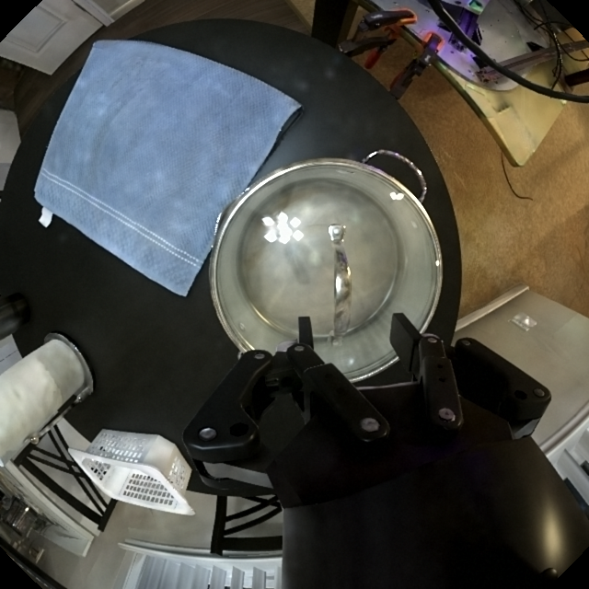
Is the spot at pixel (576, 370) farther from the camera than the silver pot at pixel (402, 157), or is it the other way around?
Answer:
spot at pixel (576, 370)
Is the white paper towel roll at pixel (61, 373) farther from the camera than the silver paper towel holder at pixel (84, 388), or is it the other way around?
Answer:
silver paper towel holder
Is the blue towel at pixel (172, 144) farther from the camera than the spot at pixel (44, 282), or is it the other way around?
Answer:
spot at pixel (44, 282)
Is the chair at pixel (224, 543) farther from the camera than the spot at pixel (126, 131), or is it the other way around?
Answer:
chair at pixel (224, 543)
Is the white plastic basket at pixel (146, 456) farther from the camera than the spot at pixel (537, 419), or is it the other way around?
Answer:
white plastic basket at pixel (146, 456)
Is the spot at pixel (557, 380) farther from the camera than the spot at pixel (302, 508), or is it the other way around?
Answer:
spot at pixel (557, 380)
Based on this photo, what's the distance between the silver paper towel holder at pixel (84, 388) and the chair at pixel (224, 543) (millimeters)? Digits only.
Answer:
598
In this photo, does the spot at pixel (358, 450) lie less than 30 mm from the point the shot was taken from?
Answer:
no
